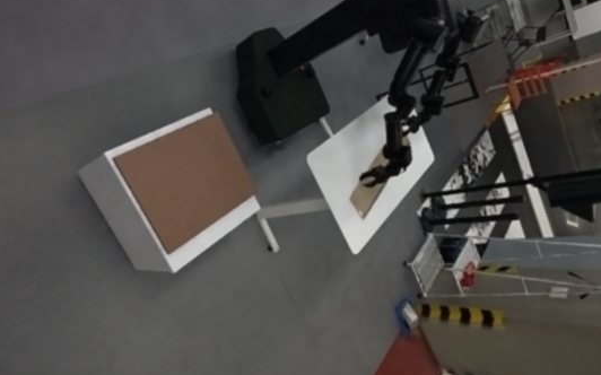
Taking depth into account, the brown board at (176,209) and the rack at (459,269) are 8.8 feet apart.
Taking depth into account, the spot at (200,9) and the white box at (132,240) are 5.3 feet apart.
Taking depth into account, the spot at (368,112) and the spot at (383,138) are 0.6 feet apart.
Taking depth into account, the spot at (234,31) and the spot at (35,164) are 5.2 feet apart.
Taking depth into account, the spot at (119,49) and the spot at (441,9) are 5.5 feet apart.
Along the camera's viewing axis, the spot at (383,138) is 7.8 feet out.
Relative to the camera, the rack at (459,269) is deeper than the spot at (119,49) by 4.3 feet.
